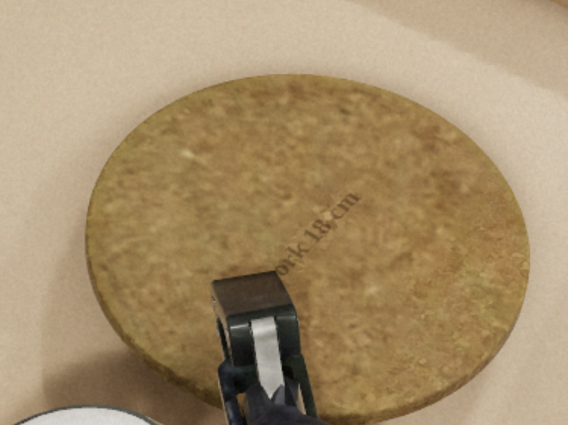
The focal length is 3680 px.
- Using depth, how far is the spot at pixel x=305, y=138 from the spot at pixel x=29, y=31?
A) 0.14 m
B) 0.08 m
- A)
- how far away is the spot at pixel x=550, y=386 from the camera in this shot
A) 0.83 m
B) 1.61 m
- B)
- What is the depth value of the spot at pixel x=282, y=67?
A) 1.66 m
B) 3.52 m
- A)
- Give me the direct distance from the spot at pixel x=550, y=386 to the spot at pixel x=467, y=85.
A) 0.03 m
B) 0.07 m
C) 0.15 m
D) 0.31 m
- C)
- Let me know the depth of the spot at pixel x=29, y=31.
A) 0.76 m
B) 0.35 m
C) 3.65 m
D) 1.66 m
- D)
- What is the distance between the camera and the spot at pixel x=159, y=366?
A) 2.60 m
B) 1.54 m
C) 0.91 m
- B)
